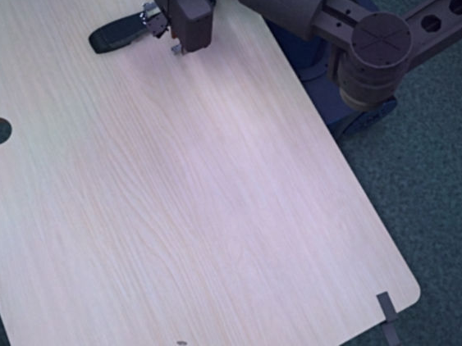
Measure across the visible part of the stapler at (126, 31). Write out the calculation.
True span: about 4.7 cm
Edge pixels: (120, 18), (132, 41)
Apparent span = sqrt((132 - 120)^2 + (41 - 18)^2) = 26 px
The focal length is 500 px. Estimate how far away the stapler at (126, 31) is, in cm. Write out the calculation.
Distance from the camera = focal length * true span / apparent span = 500 * 4.7 / 26 = 90.4 cm
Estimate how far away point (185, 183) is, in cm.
83.5
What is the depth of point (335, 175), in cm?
86.5
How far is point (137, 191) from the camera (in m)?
0.823
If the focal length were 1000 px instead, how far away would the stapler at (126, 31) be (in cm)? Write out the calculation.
Distance from the camera = focal length * true span / apparent span = 1000 * 4.7 / 26 = 180.8 cm
